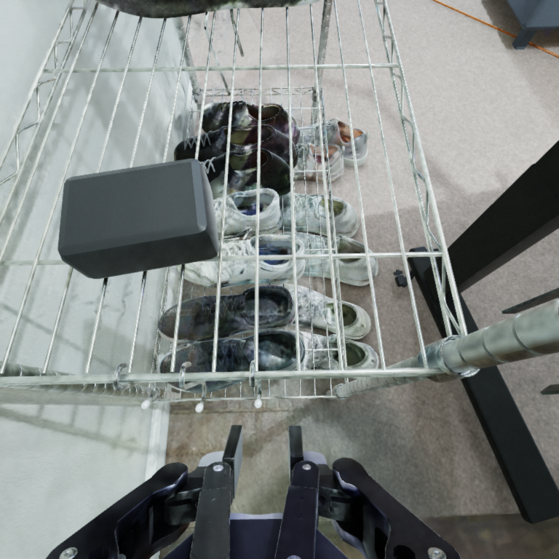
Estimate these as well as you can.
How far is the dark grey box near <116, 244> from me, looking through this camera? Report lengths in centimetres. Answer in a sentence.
The dark grey box near <116, 244> has a depth from the camera of 20.7 centimetres.
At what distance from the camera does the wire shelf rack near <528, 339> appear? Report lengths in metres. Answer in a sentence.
Seen from the camera, the wire shelf rack near <528, 339> lies at a depth of 0.143 metres.
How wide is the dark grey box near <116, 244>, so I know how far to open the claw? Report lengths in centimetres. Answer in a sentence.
Side to side, the width of the dark grey box near <116, 244> is about 10.5 centimetres.
